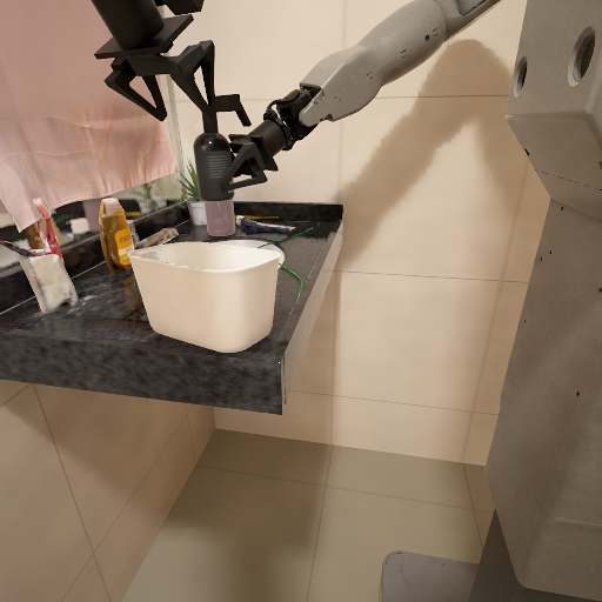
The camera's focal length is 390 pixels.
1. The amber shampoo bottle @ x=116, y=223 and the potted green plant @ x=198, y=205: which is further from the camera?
the potted green plant
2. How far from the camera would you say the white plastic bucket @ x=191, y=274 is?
44.4 cm
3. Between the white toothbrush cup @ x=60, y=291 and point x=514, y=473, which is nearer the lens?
point x=514, y=473
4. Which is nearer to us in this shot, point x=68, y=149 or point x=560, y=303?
point x=560, y=303
